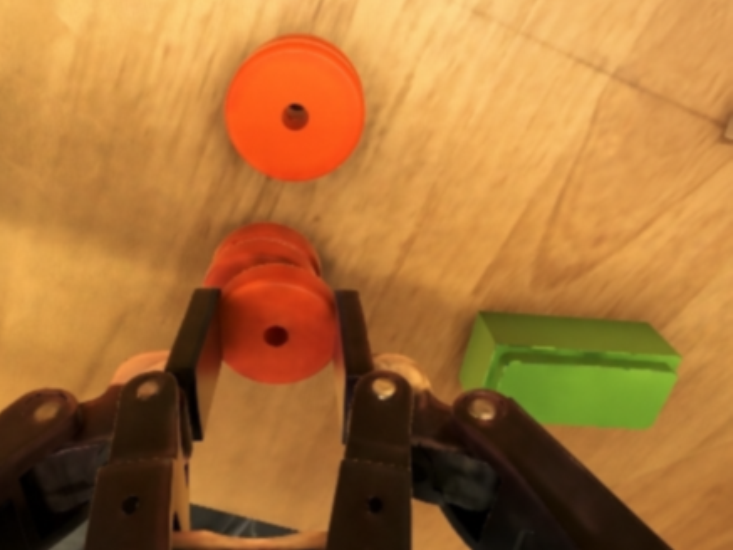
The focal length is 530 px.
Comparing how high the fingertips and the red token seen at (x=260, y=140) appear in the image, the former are lower.
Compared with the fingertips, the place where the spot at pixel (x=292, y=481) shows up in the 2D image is lower.
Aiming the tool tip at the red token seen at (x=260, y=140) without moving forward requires 4 mm to the left and 49 mm up.
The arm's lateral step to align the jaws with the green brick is 106 mm to the right.
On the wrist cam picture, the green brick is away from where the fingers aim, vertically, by 32 mm down.
